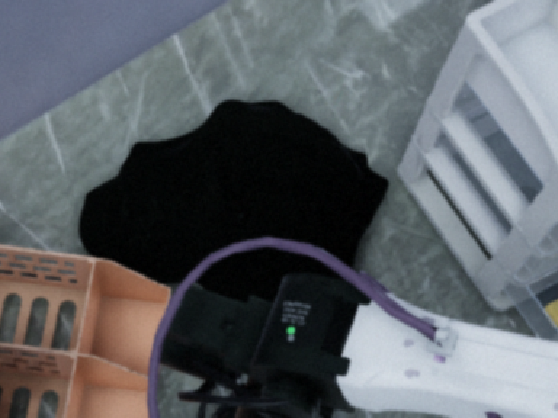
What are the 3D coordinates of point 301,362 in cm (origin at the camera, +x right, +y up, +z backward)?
(1.4, -9.3, -68.6)

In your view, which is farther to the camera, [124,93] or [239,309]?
[124,93]

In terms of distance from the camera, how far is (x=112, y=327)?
989mm

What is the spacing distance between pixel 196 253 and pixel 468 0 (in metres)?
0.400

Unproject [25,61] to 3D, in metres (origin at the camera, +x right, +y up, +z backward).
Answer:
(-0.219, 0.127, -0.982)

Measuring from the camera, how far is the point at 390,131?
109.5 cm

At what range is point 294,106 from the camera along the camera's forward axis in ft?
3.597

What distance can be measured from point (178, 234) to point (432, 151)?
0.240m

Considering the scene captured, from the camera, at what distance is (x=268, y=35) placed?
3.693 ft

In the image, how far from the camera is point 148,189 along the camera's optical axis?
102.3 cm

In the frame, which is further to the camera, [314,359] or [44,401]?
[44,401]

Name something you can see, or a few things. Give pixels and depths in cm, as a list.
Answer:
- orange file organizer (102, 324): 99.0 cm

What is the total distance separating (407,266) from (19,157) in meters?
0.371

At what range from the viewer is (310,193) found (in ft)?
3.385

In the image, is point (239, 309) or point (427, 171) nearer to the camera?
point (239, 309)

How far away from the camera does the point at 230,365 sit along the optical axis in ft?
2.445

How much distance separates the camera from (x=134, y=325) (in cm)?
99.2
